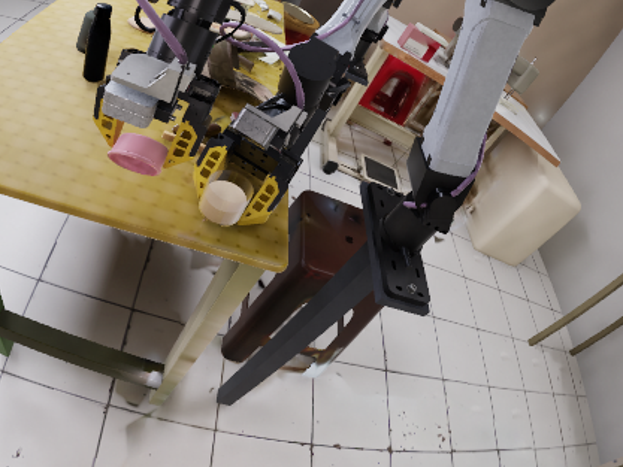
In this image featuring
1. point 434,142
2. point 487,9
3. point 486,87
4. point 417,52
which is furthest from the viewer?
point 417,52

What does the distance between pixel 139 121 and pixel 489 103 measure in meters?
0.33

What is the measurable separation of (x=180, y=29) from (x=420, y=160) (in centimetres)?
29.1

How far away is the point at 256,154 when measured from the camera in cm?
46.8

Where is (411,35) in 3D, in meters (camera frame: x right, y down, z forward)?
(0.409, -0.755, 1.424)

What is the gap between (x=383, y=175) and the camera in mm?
2097

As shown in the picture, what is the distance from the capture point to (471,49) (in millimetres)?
341

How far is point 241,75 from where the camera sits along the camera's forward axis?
64.6 centimetres

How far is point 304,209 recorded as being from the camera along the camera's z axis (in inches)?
39.89

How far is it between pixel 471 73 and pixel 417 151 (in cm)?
12.8

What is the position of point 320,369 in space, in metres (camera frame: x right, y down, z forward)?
(0.036, 0.418, 1.216)

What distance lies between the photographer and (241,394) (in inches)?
38.20

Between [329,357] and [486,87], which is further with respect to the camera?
[329,357]

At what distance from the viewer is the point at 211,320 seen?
58.5 centimetres

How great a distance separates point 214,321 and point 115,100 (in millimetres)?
397

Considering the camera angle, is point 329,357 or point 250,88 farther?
point 329,357

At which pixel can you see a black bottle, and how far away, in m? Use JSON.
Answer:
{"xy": [94, 42], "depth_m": 0.457}

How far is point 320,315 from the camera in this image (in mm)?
668
